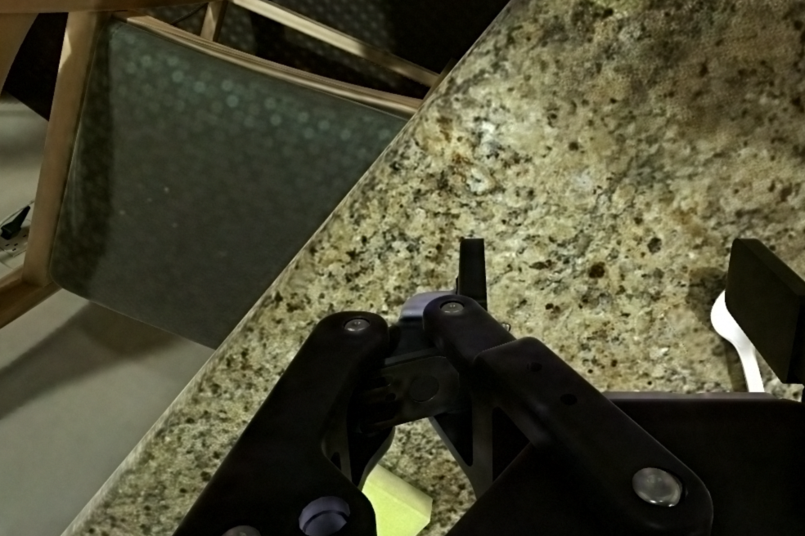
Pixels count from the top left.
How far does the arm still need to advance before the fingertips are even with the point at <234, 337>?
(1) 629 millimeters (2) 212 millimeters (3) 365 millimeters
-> (2)
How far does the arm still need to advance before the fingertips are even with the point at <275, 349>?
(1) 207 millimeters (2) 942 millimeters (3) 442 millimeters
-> (1)
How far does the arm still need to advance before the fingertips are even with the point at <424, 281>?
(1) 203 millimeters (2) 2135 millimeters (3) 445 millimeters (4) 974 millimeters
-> (1)
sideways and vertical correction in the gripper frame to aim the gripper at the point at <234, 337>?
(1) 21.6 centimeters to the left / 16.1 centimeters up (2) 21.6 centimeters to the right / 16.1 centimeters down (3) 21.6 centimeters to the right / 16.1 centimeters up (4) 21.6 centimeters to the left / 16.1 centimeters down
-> (4)
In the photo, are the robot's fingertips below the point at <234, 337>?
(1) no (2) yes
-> (1)
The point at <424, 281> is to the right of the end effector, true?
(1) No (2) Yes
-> (1)
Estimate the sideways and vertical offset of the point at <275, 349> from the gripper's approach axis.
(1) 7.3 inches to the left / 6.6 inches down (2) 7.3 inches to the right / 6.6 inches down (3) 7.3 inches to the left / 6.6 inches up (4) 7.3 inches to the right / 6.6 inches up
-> (1)
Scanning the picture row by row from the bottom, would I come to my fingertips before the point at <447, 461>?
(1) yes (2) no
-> (2)
